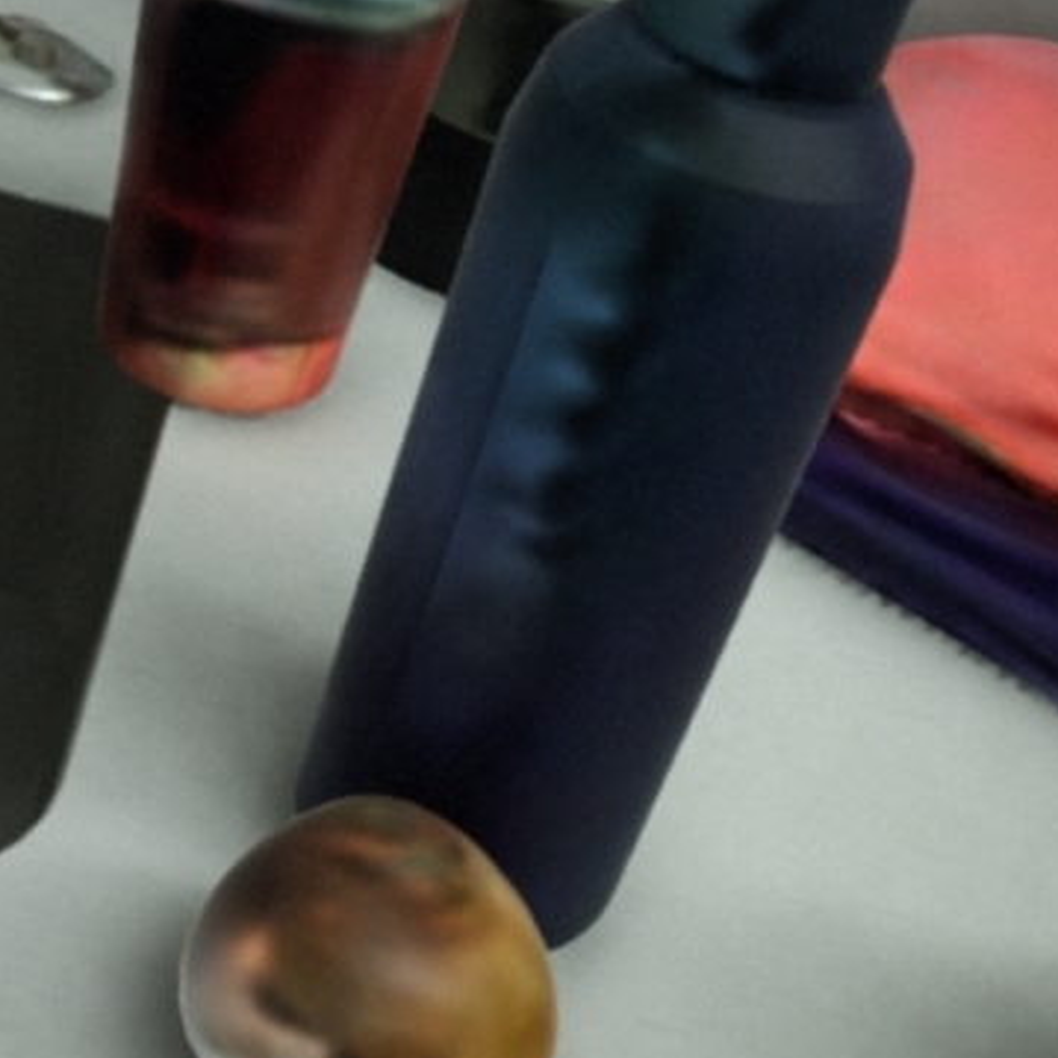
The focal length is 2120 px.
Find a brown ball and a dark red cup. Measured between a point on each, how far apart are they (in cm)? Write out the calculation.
Brown ball: pixel (372, 1018), depth ~ 34.9 cm
Dark red cup: pixel (190, 266), depth ~ 53.3 cm
Difference across the image ~ 14.9 cm
Depth difference = 53.3 - 34.9 = 18.4 cm
Straight-line distance = sqrt(difference across the image**2 + depth difference**2) = sqrt(14.9**2 + 18.4**2) = 23.7 cm
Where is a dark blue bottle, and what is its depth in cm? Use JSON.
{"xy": [643, 195], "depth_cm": 33.7}
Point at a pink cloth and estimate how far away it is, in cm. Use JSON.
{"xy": [1009, 290], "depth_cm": 65.5}
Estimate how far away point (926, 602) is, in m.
0.57
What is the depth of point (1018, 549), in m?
0.57
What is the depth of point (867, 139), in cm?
34.5
